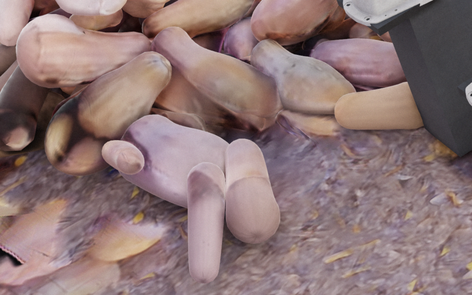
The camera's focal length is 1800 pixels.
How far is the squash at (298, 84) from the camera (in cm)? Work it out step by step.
Physical size ~ 12.3 cm
Edge pixels: (287, 109), (310, 57)
Size in pixels = sqrt((310 - 287)**2 + (109 - 57)**2) = 57 px
Distance = focal length * physical size / size in pixels = 1800 * 12.3 / 57 = 388.4 cm
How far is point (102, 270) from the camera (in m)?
3.831
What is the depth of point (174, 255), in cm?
377.6
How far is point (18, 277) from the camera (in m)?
3.936
